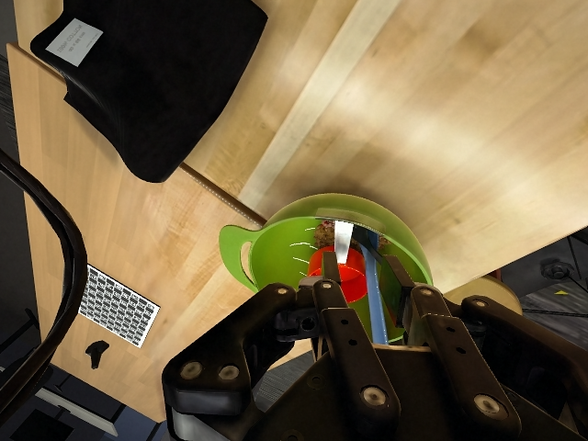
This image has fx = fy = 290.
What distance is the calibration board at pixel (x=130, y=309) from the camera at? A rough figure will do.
~0.69 metres
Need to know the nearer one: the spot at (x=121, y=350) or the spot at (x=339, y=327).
The spot at (x=339, y=327)
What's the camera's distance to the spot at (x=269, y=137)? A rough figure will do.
~0.32 metres
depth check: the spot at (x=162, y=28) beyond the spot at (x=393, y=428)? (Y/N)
Y
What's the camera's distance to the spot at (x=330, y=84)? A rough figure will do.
~0.27 metres
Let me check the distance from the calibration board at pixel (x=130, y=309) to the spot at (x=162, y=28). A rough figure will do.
~0.65 metres
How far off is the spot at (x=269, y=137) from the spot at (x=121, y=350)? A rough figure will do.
~0.93 metres
